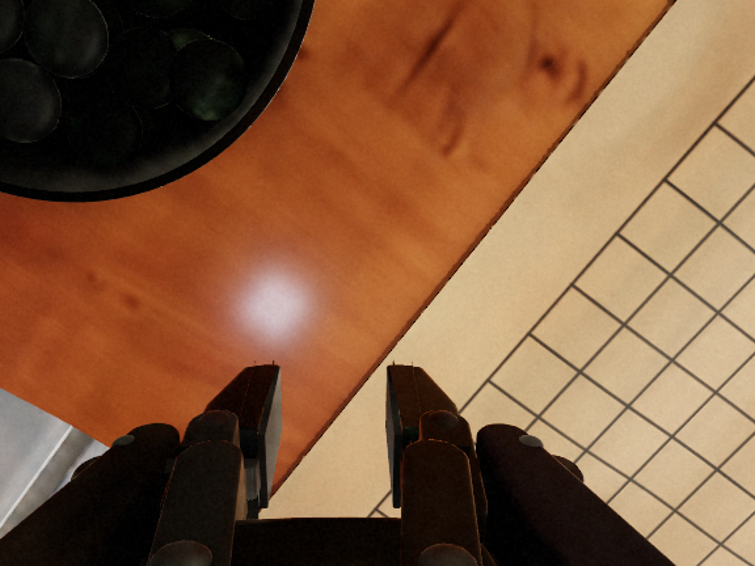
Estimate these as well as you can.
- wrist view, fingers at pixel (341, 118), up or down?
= up
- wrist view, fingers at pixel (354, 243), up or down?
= up
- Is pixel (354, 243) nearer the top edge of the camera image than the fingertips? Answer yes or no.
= yes
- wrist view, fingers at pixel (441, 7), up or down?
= up
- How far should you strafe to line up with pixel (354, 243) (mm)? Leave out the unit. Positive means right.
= 6
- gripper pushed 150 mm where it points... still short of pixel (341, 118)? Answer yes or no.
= no
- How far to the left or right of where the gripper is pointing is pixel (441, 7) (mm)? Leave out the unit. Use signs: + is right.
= 33
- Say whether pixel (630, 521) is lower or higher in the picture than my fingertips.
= lower
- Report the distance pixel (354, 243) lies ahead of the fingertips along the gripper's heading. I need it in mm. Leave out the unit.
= 72
